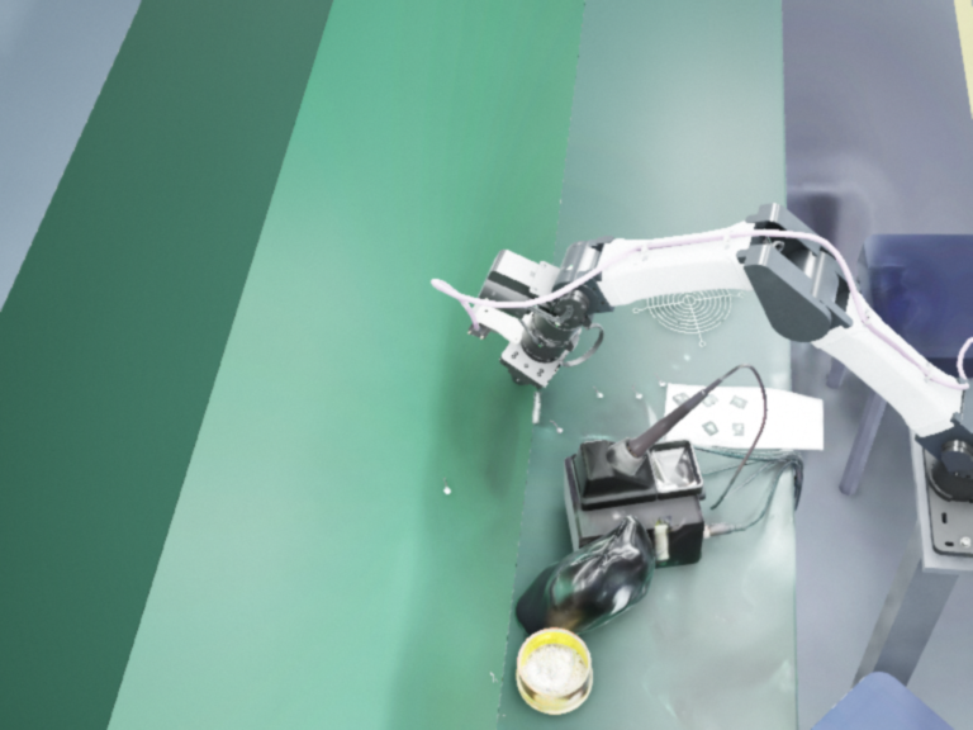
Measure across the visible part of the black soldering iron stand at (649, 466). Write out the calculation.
True size ~ 14.5 cm
Endpoints: (574, 478), (697, 460)
Size in pixels = sqrt((697 - 574)**2 + (478 - 460)**2) = 124 px
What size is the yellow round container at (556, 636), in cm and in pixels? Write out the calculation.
True size ~ 9.2 cm
Endpoints: (554, 628), (554, 713)
Size in pixels = 713 - 628 = 85 px
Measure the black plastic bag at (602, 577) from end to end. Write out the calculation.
True size ~ 18.0 cm
Endpoints: (522, 630), (652, 546)
Size in pixels = sqrt((652 - 522)**2 + (630 - 546)**2) = 155 px
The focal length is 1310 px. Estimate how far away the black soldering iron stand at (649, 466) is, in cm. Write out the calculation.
Depth = focal length * true size / size in pixels = 1310 * 14.5 / 124 = 153.2 cm
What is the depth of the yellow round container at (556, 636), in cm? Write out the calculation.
Depth = focal length * true size / size in pixels = 1310 * 9.2 / 85 = 141.8 cm
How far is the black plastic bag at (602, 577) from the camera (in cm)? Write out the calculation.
Depth = focal length * true size / size in pixels = 1310 * 18.0 / 155 = 152.1 cm
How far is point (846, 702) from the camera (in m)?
1.770
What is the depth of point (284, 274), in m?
1.871
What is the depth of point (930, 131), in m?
3.047
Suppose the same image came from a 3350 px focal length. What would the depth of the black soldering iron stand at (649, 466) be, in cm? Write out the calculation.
Depth = focal length * true size / size in pixels = 3350 * 14.5 / 124 = 391.7 cm
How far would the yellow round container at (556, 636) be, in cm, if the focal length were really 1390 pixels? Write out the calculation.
Depth = focal length * true size / size in pixels = 1390 * 9.2 / 85 = 150.4 cm
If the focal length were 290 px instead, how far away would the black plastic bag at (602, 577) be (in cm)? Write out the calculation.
Depth = focal length * true size / size in pixels = 290 * 18.0 / 155 = 33.7 cm
